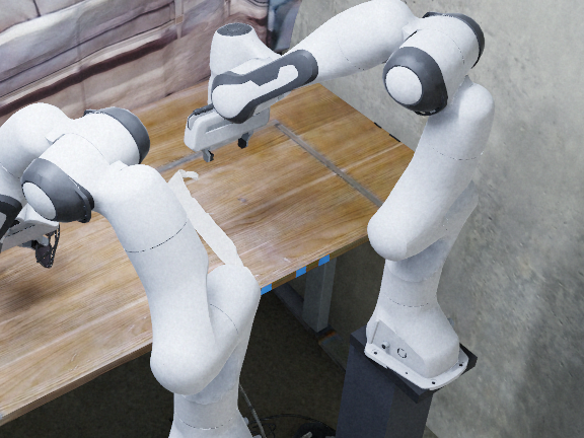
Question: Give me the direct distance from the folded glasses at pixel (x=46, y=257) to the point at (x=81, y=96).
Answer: Best guess: 0.63 m.

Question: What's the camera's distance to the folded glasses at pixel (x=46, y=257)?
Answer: Close to 2.04 m.

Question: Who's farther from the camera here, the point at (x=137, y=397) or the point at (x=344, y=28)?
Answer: The point at (x=137, y=397), it's more distant.

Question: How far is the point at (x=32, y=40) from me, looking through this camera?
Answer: Approximately 2.29 m.

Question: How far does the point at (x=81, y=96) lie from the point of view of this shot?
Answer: About 2.53 m from the camera.

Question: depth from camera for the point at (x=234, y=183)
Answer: About 2.47 m from the camera.

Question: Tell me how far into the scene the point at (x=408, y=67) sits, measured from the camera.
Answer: Around 1.58 m.

